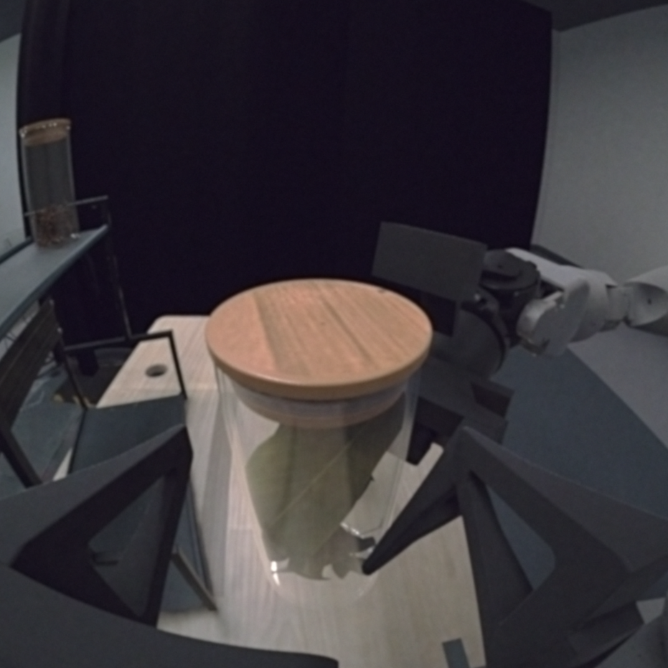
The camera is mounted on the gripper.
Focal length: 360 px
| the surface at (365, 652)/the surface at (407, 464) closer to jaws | the surface at (365, 652) |
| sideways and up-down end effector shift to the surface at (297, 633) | left: 38 millimeters; down: 317 millimeters |
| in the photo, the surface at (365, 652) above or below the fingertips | below |
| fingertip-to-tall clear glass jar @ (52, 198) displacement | left: 329 millimeters; up: 88 millimeters; forward: 262 millimeters |
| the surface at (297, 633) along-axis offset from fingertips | 37 millimeters |
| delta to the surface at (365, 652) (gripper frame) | right: 30 millimeters; down: 321 millimeters; forward: 15 millimeters |
